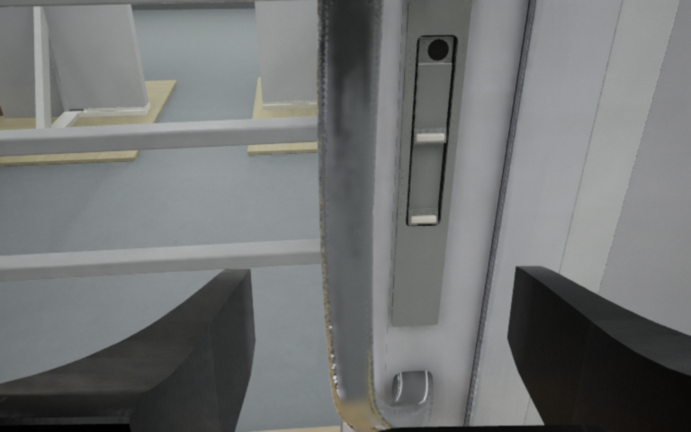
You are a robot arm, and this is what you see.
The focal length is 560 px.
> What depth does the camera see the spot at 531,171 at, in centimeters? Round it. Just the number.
27
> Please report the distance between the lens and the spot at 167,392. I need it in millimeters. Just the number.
73
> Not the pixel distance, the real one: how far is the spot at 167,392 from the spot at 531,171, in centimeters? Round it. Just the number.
23
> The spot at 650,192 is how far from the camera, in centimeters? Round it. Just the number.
28
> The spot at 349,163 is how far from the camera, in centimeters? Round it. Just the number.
20
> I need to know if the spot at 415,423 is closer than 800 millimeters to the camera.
yes
